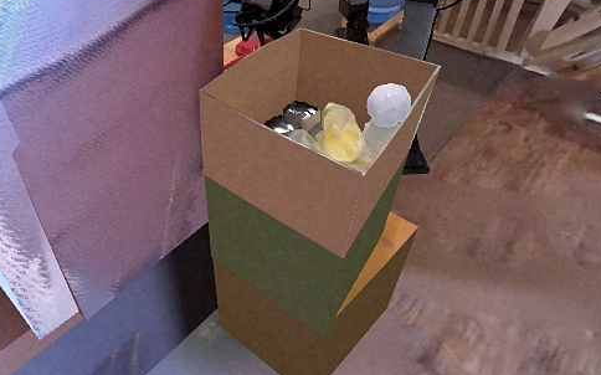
1. If I drew a straight line from pixel <352, 340> to the green cardboard box at <294, 250>, how long would it be?
Straight line: 493 millimeters.
2. How far away does the green cardboard box at <294, 250> sit from the point where this was shot?
I'd estimate 759 millimeters.
3. Next: depth of pixel <347, 76> minus depth of pixel <239, 117>.
192 millimeters, approximately.
